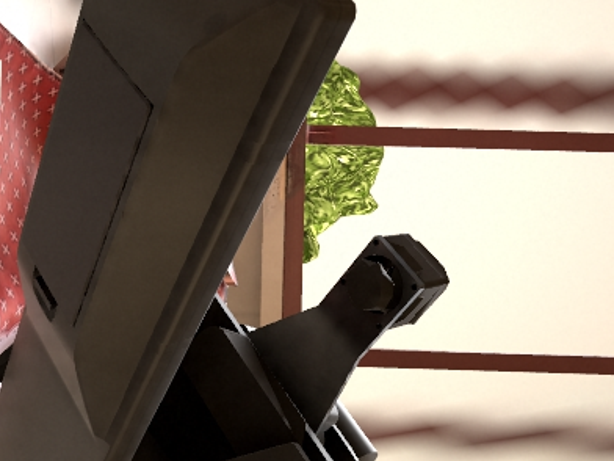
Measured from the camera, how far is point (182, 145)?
4.69 inches

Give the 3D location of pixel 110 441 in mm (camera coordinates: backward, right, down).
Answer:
(-172, -44, 47)

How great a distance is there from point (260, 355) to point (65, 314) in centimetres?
15.2

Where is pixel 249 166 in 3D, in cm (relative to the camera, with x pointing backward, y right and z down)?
(-12.3, -0.9, -1.0)

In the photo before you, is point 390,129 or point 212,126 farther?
point 390,129

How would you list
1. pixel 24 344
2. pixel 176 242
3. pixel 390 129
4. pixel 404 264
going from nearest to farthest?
pixel 176 242
pixel 24 344
pixel 404 264
pixel 390 129

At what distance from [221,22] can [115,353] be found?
0.248 feet

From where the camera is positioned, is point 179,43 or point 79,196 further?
point 79,196

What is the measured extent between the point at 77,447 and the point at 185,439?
0.113m

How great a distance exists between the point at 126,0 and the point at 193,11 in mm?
14

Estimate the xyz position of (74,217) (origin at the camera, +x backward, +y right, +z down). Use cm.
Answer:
(-13.8, -4.3, -0.2)

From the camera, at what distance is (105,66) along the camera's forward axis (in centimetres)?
12.2

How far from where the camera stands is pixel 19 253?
16.1 centimetres

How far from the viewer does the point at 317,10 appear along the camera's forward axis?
105 mm

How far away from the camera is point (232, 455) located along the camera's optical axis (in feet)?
0.924

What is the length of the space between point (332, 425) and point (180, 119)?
23.2 cm

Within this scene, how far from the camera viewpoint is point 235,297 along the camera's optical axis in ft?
4.300

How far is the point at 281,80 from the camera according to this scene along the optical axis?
11.3cm

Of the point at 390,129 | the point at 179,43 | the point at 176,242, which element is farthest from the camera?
the point at 390,129

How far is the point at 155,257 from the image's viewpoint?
136 millimetres

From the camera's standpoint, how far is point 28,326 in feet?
0.619

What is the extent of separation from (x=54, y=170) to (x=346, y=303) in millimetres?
159

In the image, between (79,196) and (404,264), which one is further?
(404,264)
